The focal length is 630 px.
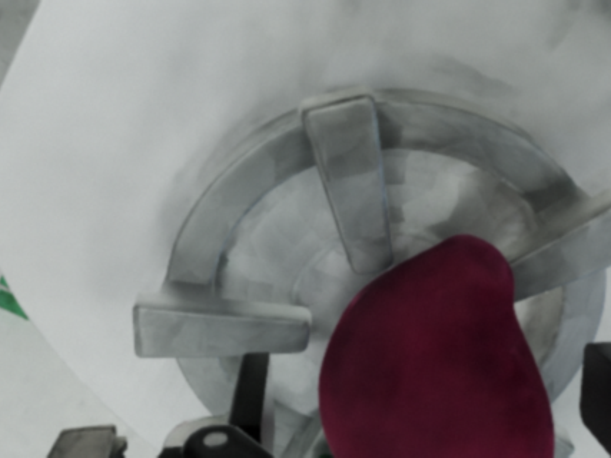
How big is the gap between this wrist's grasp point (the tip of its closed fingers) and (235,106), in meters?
0.08

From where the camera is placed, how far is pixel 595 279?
18.1 centimetres

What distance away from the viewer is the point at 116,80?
168 millimetres

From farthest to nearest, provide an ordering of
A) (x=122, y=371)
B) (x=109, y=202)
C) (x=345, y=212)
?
(x=122, y=371)
(x=109, y=202)
(x=345, y=212)

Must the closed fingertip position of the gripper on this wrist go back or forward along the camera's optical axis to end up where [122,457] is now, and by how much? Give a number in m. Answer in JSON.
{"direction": "back", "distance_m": 0.061}

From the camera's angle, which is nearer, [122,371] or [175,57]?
[175,57]

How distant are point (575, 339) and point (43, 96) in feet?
0.55

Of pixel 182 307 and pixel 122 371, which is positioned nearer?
pixel 182 307

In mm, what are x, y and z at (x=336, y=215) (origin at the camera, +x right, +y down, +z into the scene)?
(8, -3, 157)

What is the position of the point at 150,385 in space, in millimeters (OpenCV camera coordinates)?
(-52, 53, 212)

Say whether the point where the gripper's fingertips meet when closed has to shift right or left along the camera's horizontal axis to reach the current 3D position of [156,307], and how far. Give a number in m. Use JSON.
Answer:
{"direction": "left", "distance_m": 0.069}

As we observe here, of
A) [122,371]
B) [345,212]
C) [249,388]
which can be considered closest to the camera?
[249,388]

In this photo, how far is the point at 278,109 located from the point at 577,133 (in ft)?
0.27

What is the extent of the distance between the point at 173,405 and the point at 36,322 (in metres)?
0.05

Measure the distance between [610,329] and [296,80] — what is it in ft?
0.42

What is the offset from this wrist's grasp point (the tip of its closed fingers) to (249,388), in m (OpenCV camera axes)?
(-0.041, -0.002, -0.033)

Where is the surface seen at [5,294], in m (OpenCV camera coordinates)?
(-0.338, 0.073, 0.711)

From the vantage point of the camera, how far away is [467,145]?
164 mm

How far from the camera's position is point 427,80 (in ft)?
0.55

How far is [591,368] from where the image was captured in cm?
15.3

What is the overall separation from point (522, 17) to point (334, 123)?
0.196 feet

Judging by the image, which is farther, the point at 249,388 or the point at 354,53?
the point at 354,53

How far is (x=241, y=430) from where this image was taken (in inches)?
4.55

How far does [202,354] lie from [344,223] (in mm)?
55

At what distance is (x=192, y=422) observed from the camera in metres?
0.13

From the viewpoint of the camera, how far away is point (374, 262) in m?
0.16

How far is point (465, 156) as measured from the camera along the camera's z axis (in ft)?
0.54
